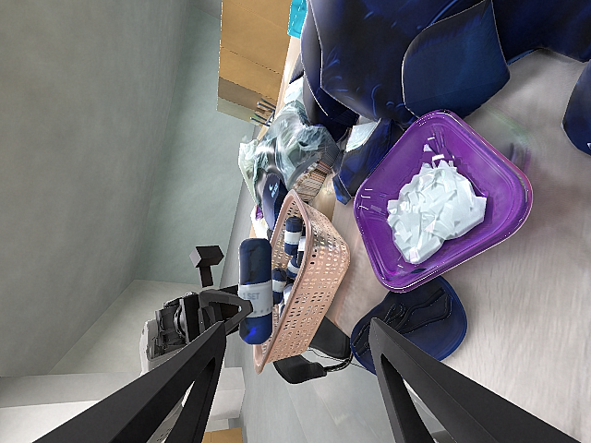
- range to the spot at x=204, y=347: 0.084 metres
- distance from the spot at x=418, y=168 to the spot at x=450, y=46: 0.140 metres
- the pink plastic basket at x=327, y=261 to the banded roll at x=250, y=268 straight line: 0.159 metres
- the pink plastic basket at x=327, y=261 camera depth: 0.389 metres
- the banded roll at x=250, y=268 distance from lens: 0.277 metres
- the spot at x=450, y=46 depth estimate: 0.225 metres
